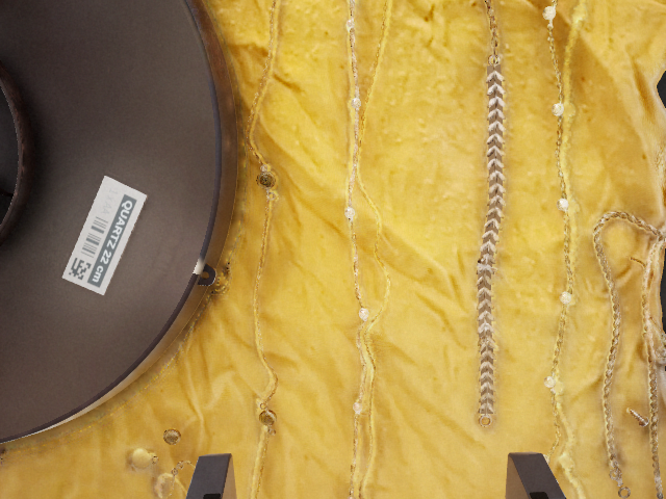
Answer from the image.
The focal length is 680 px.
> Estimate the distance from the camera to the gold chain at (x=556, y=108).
about 224 millimeters
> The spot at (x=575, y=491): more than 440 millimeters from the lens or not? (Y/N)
N
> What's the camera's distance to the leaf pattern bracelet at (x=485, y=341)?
about 239 millimeters
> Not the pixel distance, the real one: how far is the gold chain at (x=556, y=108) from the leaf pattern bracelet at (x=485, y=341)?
about 83 millimeters
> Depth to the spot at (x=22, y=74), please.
about 209 millimeters
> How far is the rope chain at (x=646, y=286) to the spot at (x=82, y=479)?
about 212 millimeters
